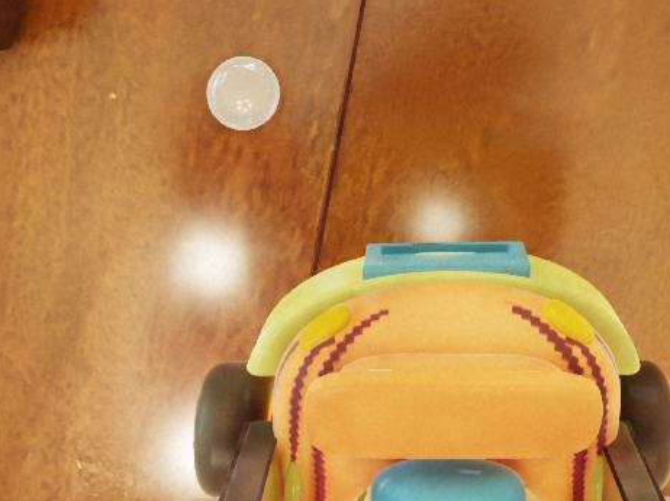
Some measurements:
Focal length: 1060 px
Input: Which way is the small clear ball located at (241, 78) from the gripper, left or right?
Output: Left.
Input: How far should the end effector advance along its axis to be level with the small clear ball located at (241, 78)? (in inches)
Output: 3.3 in.
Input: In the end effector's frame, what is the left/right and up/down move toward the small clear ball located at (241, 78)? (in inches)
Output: 2.0 in to the left, 2.6 in up.
